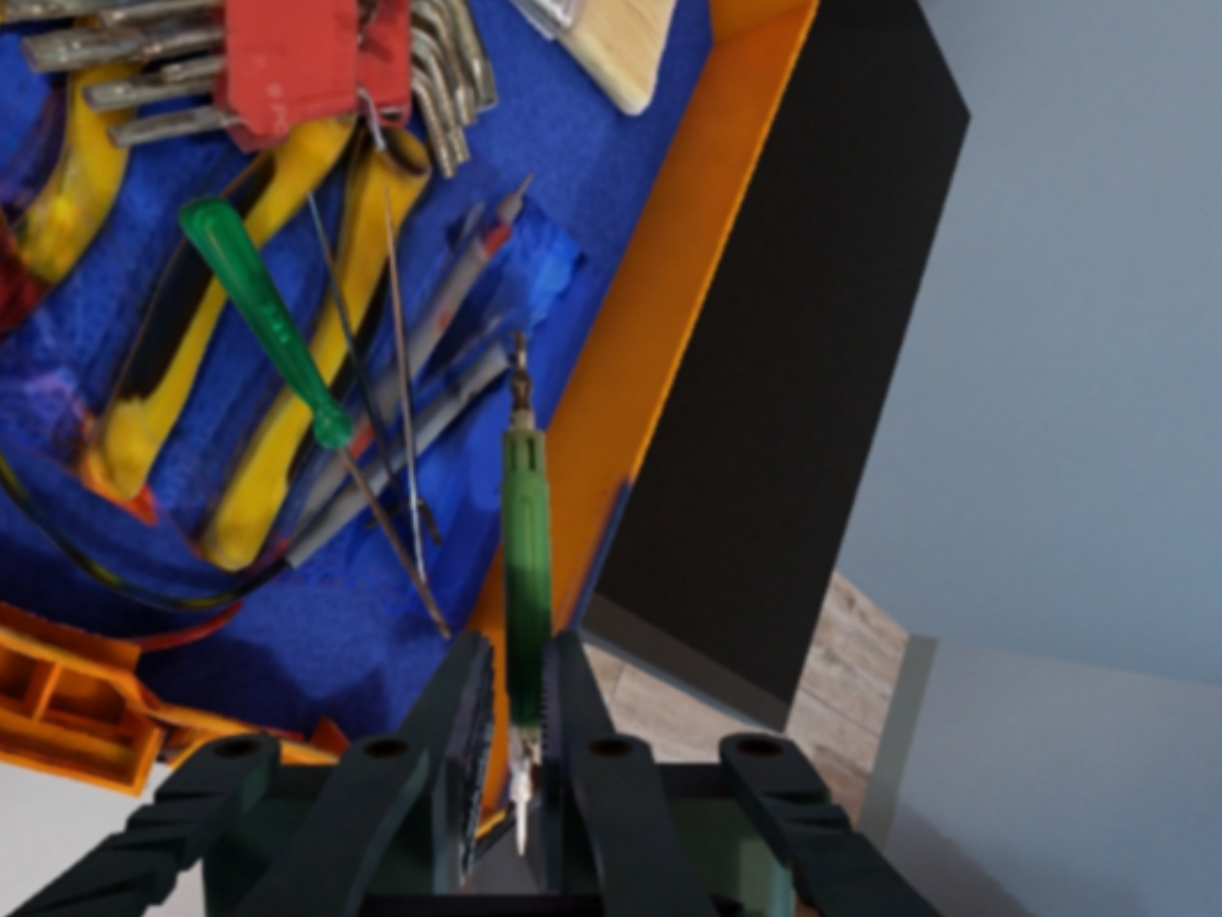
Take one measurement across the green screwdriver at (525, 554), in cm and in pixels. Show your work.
Actual span ≈ 9.6 cm
Endpoints: (519, 331), (532, 767)
Span in pixels = sqrt((532 - 519)^2 + (767 - 331)^2) = 436 px
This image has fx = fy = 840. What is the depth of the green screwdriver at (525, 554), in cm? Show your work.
Depth = focal length * actual span / span in pixels = 840 * 9.6 / 436 = 18.5 cm
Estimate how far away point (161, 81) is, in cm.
19.5
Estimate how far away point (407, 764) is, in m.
0.107
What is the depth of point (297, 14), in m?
0.206
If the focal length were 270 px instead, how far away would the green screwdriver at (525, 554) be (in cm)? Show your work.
Depth = focal length * actual span / span in pixels = 270 * 9.6 / 436 = 5.9 cm
